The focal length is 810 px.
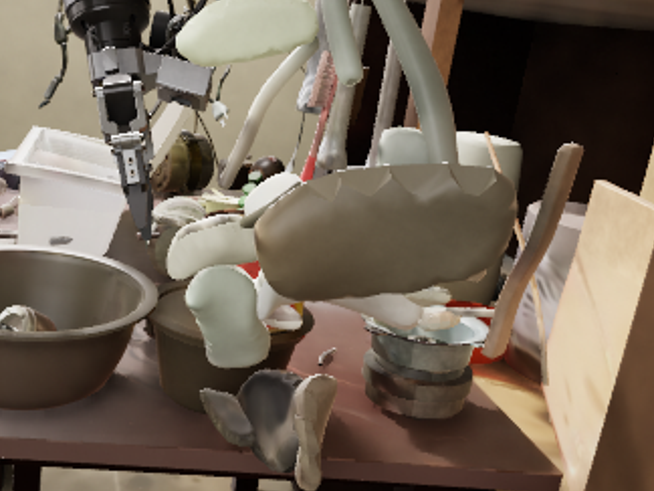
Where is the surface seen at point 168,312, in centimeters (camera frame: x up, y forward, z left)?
(-4.9, 59.2, 11.7)

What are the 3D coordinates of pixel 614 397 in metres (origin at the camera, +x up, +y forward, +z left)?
(-0.063, 0.347, -0.119)

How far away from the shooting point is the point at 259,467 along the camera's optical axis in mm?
552

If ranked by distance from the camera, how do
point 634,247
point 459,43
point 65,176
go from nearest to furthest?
point 634,247, point 65,176, point 459,43

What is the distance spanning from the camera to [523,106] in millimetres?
1383

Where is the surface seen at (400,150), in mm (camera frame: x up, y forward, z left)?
(49, 420, -37)

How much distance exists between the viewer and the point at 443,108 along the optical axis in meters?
0.420

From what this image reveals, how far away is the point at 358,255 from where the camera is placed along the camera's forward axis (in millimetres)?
413

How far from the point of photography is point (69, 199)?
84.3 centimetres

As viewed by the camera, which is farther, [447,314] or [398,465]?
[398,465]

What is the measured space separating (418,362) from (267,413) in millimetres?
163

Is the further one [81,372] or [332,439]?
[332,439]

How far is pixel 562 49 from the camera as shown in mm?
1284

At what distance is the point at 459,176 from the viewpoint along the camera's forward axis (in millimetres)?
397

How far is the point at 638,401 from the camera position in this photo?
332 mm

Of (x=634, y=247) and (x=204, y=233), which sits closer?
(x=204, y=233)

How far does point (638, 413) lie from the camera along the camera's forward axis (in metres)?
0.332

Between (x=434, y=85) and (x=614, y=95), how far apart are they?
80.8 centimetres

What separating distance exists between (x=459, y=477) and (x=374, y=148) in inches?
16.57

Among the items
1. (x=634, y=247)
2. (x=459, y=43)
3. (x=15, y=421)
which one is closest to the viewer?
(x=634, y=247)

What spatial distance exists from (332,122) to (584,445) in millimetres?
575

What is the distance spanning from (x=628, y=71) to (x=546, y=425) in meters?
0.560

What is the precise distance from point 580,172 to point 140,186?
76.5cm
